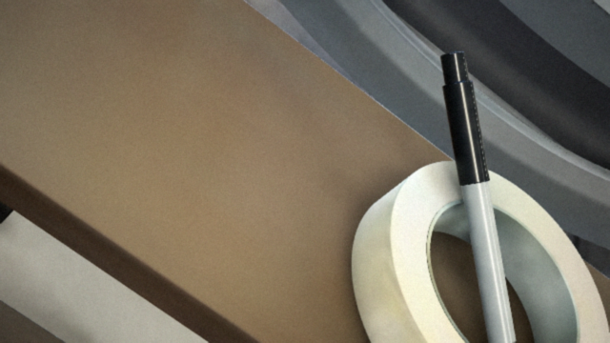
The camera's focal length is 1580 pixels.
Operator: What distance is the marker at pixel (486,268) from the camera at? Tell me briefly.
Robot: From the viewpoint of this photo, the marker at pixel (486,268) is 60.8 centimetres away.
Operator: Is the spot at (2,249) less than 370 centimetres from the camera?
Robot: yep
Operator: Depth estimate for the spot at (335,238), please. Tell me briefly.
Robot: Measured from the camera, the spot at (335,238) is 59.7 centimetres away.
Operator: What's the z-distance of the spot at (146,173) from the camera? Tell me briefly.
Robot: Measured from the camera, the spot at (146,173) is 55.3 centimetres away.
